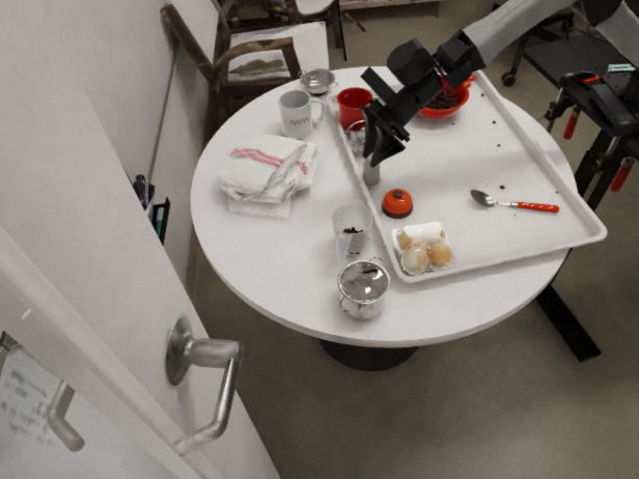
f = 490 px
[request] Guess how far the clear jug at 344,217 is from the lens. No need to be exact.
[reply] It's roughly 1.0 m from the lens.
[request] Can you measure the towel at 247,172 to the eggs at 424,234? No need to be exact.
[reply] Around 0.4 m.
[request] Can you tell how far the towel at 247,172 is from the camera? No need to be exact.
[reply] Roughly 1.1 m from the viewpoint.
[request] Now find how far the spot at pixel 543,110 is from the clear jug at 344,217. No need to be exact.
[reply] Somewhere around 1.8 m.
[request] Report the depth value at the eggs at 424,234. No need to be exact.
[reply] It's 1.0 m away.
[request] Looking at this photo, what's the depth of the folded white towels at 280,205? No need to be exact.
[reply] It's roughly 1.1 m from the lens.
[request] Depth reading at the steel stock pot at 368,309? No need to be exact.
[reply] 0.9 m from the camera.
